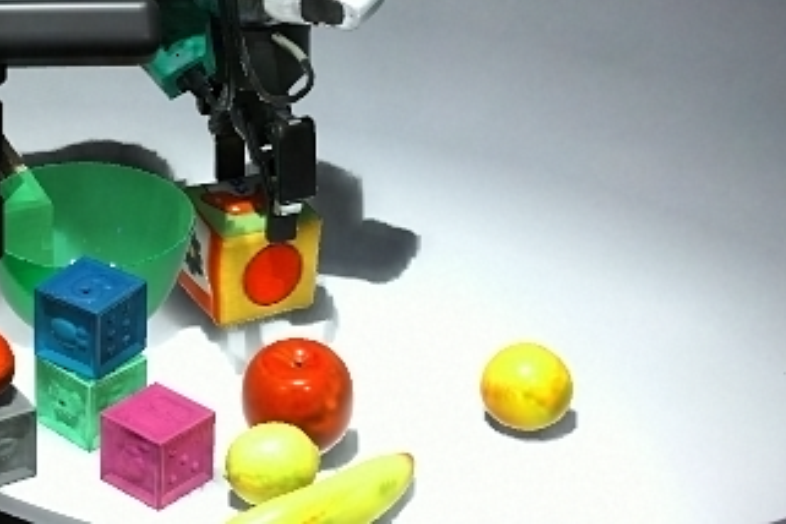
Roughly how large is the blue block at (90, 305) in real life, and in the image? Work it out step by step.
Physical size ≈ 8.3 cm
Edges: (90, 259), (90, 379)
Size in the image = 379 - 259 = 120 px
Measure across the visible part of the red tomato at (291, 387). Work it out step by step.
Physical size ≈ 7.6 cm
Edges: (245, 371), (354, 409)
Size in the image = sqrt((354 - 245)^2 + (409 - 371)^2) = 115 px
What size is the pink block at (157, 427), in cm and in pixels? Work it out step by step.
Physical size ≈ 8.9 cm
Edges: (157, 381), (157, 511)
Size in the image = 511 - 381 = 130 px
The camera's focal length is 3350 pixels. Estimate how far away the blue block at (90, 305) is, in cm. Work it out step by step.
Depth = focal length * physical size / size in the image = 3350 * 8.3 / 120 = 231.7 cm
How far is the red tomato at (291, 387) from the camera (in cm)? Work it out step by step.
Depth = focal length * physical size / size in the image = 3350 * 7.6 / 115 = 221.4 cm
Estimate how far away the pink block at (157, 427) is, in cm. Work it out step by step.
Depth = focal length * physical size / size in the image = 3350 * 8.9 / 130 = 229.3 cm
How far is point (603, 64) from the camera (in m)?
2.719
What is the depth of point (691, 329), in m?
2.365
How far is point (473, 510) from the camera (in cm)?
216.7
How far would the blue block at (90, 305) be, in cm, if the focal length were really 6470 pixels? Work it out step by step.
Depth = focal length * physical size / size in the image = 6470 * 8.3 / 120 = 447.5 cm
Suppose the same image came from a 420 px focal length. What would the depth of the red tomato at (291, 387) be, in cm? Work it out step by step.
Depth = focal length * physical size / size in the image = 420 * 7.6 / 115 = 27.8 cm
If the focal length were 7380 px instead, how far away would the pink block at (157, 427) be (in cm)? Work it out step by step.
Depth = focal length * physical size / size in the image = 7380 * 8.9 / 130 = 505.2 cm
